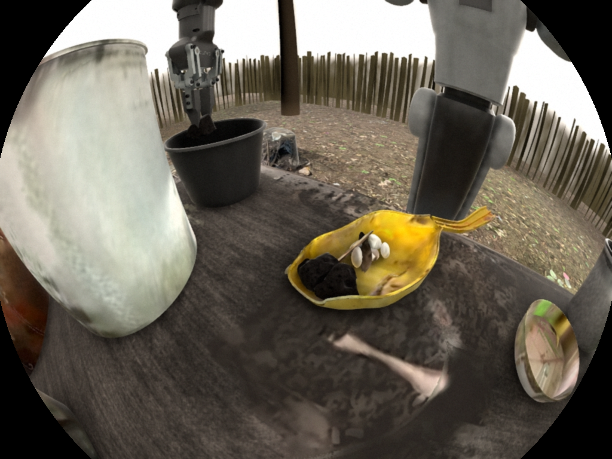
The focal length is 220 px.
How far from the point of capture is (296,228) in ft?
0.786

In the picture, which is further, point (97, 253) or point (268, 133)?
point (268, 133)

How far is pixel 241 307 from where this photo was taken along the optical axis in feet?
0.537

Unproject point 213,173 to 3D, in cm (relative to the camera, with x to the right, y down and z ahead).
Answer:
(-10.6, -6.5, 22.7)

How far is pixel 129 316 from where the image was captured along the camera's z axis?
12.1 cm

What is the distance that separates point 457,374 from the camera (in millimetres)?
111

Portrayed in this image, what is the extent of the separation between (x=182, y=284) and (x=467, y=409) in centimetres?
25.9

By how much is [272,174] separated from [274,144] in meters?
1.541

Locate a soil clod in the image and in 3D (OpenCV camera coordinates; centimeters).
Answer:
(192,132), at (-15.7, -13.3, 25.0)

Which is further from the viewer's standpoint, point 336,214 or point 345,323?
point 336,214

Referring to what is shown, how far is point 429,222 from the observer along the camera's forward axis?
0.656ft

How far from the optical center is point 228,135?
0.314m

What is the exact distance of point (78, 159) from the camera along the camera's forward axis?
0.064 metres

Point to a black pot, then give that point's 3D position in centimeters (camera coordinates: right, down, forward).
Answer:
[213, 171], at (-10.6, -6.6, 22.5)

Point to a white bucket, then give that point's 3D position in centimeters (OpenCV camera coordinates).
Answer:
(77, 155), at (-12.1, -3.9, 6.3)

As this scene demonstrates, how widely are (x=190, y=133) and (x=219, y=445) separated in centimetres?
33.5

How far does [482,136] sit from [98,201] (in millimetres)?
594

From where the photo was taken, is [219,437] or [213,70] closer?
[219,437]

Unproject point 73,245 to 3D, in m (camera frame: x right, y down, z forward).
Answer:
(-0.137, 0.009, 0.074)

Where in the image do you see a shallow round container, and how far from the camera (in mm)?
(523, 336), 101 mm

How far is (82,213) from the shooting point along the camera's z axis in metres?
0.075
